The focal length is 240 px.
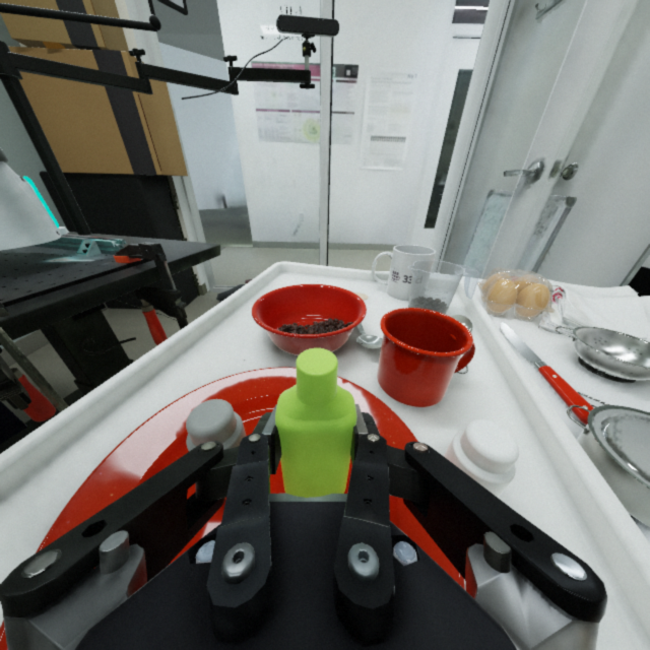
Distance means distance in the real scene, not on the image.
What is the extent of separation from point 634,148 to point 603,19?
0.419 m

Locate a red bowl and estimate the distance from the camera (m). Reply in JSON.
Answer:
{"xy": [298, 299], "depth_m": 0.410}

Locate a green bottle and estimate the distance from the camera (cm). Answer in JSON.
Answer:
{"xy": [316, 437], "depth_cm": 11.8}

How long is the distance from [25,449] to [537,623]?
317 mm

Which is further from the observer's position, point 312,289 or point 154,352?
point 312,289

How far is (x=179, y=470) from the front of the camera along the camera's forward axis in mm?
88

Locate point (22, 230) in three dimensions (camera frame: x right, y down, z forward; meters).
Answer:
(-0.438, -0.138, 0.346)

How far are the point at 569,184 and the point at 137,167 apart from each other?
221.8cm

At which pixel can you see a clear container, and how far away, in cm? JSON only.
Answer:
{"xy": [432, 285], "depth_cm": 39.1}

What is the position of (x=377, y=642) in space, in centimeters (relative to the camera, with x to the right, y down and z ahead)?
(1.0, 5.9, 4.4)

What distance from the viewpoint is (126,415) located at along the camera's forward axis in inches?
9.63

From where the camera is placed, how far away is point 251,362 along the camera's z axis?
0.319 meters

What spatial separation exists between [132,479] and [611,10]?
1629mm

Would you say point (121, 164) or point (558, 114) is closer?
point (558, 114)

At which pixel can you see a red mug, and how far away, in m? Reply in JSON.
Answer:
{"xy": [421, 359], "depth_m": 0.223}

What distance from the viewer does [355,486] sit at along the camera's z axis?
73 millimetres

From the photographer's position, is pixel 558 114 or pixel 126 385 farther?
pixel 558 114

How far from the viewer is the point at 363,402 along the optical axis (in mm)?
240

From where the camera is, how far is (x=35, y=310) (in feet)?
0.919

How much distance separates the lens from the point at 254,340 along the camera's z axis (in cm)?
36.1

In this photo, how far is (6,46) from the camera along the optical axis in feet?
1.559
